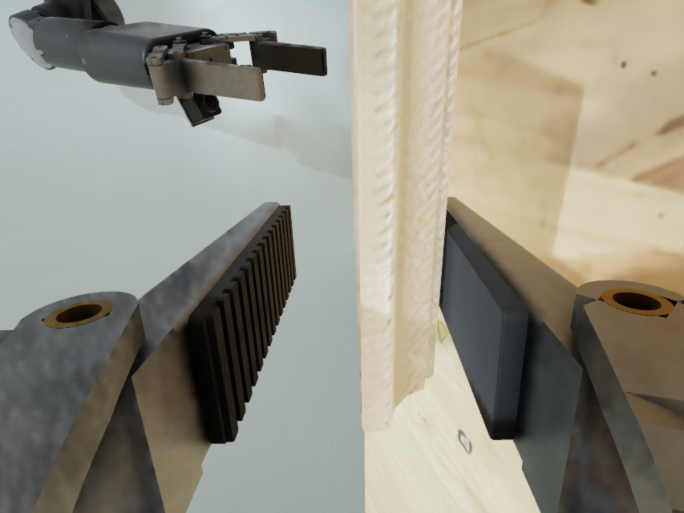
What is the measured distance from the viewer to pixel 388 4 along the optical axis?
6.1 centimetres

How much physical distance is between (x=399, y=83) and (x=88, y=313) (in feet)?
0.174

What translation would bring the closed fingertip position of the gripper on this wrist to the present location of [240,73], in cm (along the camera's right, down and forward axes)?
(-7.4, -12.1, 17.8)

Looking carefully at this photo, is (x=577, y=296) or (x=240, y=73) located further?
(x=240, y=73)

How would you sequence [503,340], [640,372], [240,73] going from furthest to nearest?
1. [240,73]
2. [503,340]
3. [640,372]

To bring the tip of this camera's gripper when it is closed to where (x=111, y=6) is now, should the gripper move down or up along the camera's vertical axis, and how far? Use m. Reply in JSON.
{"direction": "up", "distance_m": 0.281}

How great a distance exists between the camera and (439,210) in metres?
0.082

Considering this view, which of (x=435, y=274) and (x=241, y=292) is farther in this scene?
(x=435, y=274)

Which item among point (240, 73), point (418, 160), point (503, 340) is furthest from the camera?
point (240, 73)

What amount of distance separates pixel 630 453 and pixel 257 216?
0.084 meters

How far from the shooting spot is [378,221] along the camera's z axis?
0.246 feet

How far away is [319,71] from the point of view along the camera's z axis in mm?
351

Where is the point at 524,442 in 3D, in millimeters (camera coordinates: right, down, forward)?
(23, 24, 53)

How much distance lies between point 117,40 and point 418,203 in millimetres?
371

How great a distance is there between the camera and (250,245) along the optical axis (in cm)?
8.0

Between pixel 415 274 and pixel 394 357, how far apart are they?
0.061ft

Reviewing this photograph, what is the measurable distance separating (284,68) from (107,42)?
0.142 metres

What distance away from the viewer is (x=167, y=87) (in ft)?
1.011

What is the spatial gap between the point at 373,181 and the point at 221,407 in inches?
1.66

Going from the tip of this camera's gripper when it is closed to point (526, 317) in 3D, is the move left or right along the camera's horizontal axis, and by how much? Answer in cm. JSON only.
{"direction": "right", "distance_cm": 1.7}

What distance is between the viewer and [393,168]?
0.071 metres

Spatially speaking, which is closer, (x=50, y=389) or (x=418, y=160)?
(x=50, y=389)

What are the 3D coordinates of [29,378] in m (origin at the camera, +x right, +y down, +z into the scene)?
(-0.024, 0.009, 0.033)

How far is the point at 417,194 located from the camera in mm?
78

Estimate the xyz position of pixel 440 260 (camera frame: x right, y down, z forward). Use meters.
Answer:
(0.021, 0.001, 0.087)

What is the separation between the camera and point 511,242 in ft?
0.238

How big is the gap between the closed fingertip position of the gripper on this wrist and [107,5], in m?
0.540
